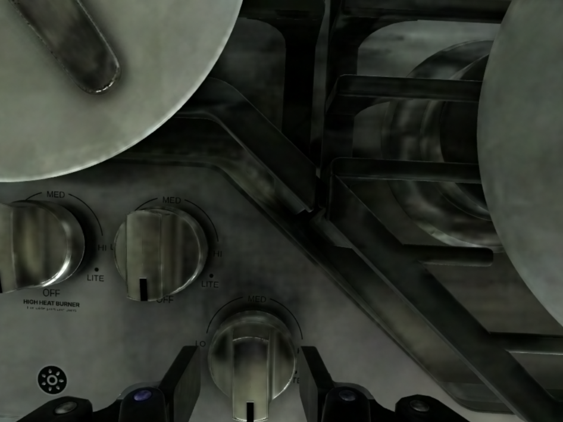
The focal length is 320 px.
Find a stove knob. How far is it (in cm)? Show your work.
Location: (263, 351)
Edges: (231, 315), (273, 399)
Span in the image = √((273 − 231)² + (399 − 315)²) = 94 px
True span ≈ 4.3 cm
Distance = focal length × true span ÷ span in the image = 320 × 4.3 ÷ 94 = 14.6 cm
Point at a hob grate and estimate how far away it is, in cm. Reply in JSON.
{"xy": [298, 179], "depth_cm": 14.0}
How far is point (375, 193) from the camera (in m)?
0.200
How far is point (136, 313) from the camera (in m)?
0.174
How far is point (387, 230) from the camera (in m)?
0.135
